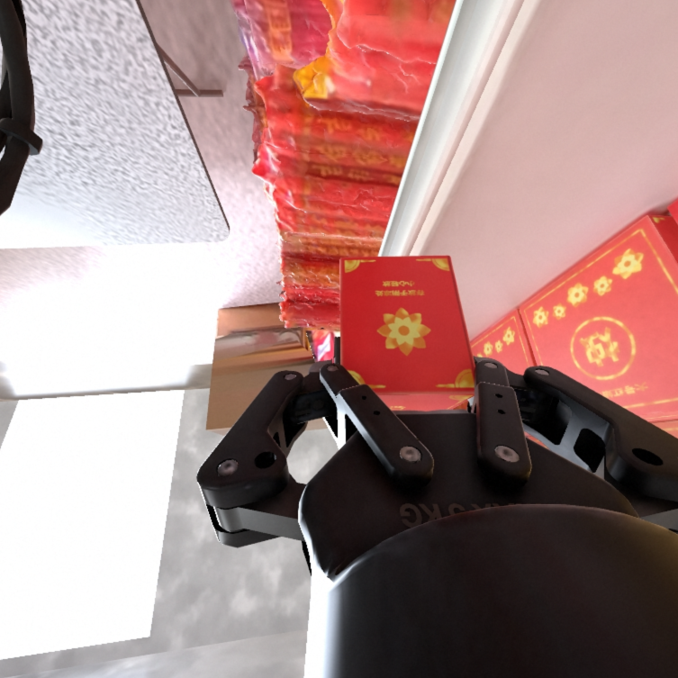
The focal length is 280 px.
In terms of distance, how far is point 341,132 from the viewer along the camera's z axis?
1.418 feet

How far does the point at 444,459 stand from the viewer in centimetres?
7.9

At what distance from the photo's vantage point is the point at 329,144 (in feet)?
1.485

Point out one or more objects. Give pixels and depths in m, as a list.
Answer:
- red incense packs [369,94]: 0.358 m

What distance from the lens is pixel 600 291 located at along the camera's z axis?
231 mm

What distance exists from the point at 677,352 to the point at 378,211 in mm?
470

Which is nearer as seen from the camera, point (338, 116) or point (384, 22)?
point (384, 22)

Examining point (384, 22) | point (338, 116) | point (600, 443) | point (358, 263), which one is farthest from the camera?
point (338, 116)

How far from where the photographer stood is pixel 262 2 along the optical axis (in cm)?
57.5

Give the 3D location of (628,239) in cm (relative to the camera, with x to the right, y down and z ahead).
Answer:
(22.1, -7.6, 21.1)

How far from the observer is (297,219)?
23.06 inches

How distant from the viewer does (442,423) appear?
3.64 inches

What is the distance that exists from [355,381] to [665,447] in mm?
93

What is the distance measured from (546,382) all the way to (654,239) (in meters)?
0.186

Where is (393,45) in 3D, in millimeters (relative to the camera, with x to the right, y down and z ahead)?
(54, -287, 272)

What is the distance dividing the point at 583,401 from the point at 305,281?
77.0 centimetres

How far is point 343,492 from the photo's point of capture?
7.0 cm

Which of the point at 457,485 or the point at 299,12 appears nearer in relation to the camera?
the point at 457,485
